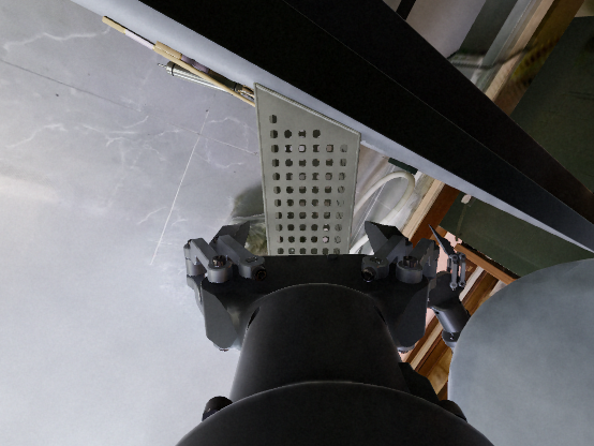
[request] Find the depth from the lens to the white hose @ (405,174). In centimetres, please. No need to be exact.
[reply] Its depth is about 78 cm.
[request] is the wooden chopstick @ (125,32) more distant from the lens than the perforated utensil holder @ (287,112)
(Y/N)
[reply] Y
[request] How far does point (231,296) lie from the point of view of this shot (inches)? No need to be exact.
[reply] The camera is 5 in from point (231,296).
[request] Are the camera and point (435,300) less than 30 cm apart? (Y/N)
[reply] N
